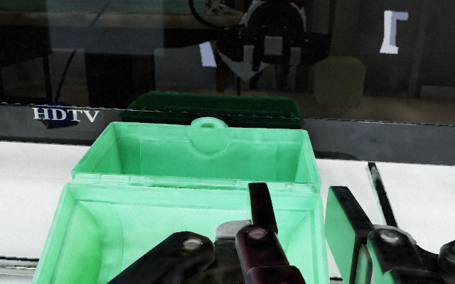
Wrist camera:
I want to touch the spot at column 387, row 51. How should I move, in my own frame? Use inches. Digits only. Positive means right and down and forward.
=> 3.1, -1.8, 5.5
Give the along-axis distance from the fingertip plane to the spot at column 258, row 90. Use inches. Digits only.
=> 5.7
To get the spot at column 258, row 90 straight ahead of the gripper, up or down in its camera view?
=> up
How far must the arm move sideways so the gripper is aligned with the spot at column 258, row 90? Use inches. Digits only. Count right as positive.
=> -0.2
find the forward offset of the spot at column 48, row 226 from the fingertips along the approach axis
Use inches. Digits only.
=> 4.4
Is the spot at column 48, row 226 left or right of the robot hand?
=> left
